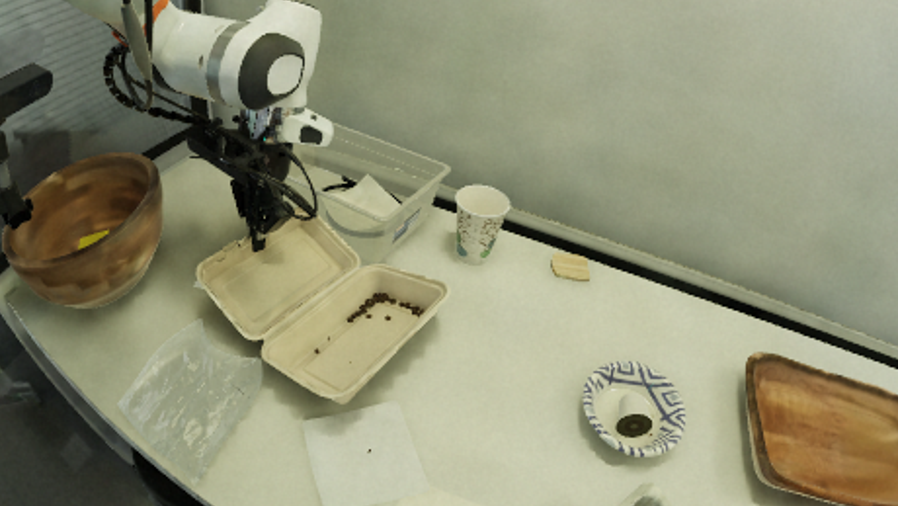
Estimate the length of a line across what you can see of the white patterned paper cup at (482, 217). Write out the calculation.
Real size ≈ 13.0 cm
Edges: (482, 186), (482, 263)
Apparent size = 263 - 186 = 77 px
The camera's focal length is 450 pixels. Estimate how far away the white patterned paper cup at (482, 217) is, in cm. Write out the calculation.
Depth = focal length × real size / apparent size = 450 × 13.0 / 77 = 76.0 cm
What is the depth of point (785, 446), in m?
0.538
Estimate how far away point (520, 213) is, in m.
0.910
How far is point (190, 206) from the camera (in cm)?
73.7
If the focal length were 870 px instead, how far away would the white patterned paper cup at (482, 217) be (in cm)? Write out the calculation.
Depth = focal length × real size / apparent size = 870 × 13.0 / 77 = 146.9 cm
